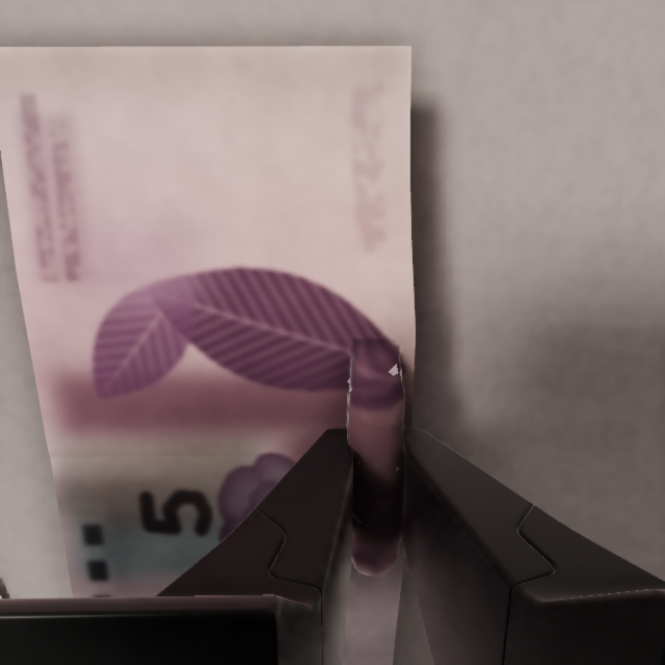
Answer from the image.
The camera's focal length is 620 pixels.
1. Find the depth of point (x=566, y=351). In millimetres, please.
I'd estimate 130 millimetres.
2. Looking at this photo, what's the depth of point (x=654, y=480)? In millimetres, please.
Its depth is about 142 millimetres.
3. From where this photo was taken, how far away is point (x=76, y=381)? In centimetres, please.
Somewhere near 10.6 centimetres.
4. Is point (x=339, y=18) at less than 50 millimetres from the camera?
no
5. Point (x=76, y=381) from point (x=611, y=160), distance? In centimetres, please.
roughly 10.6 centimetres
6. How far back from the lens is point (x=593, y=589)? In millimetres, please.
I'd estimate 58 millimetres.
